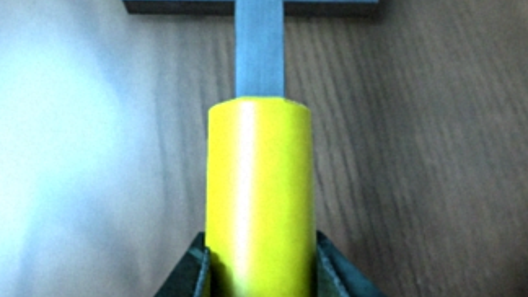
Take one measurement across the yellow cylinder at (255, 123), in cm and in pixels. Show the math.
Physical size ≈ 2.2 cm
Edge pixels: (208, 125), (311, 121)
Apparent size = √((311 - 208)² + (125 - 121)²) = 103 px
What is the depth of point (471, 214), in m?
0.167
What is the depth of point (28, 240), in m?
0.169
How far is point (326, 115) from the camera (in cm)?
18.0
